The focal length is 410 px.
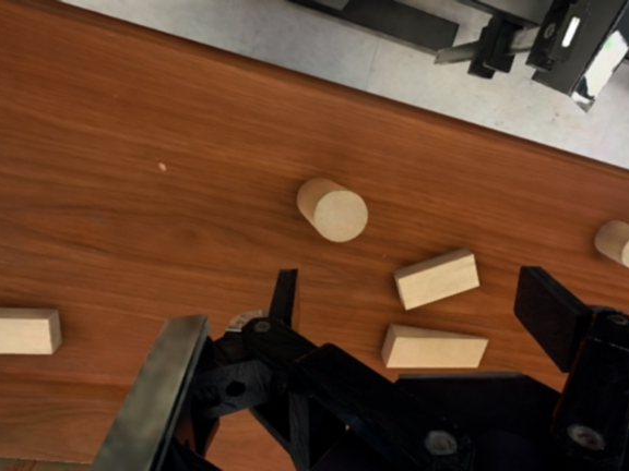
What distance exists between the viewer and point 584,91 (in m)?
0.303

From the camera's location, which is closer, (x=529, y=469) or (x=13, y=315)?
(x=529, y=469)

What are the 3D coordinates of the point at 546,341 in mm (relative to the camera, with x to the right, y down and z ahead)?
(79, 36, 133)

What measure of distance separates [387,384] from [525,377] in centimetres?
3.7

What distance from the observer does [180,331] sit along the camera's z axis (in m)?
0.105

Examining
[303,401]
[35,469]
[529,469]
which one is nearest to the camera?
[529,469]

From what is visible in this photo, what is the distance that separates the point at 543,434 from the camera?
0.251ft

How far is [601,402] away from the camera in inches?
2.97

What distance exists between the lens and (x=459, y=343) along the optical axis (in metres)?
0.335

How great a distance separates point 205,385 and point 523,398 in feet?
0.246

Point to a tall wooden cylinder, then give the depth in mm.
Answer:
(334, 203), 232 mm

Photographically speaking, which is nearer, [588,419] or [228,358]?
[588,419]

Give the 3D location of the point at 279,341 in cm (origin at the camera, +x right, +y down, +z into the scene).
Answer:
(-0.9, 2.7, 10.5)

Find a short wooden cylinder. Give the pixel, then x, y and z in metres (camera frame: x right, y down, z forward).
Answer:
[609,238], at (0.230, 0.002, 0.304)

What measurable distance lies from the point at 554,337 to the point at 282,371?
92mm

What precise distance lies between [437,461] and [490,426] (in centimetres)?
2.1

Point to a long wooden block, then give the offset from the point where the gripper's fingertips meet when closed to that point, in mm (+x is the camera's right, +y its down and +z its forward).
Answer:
(440, 352), offset (67, 81, 164)

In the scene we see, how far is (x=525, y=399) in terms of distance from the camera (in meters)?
0.086

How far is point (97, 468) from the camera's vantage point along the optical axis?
0.224 ft

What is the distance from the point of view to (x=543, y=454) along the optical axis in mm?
73
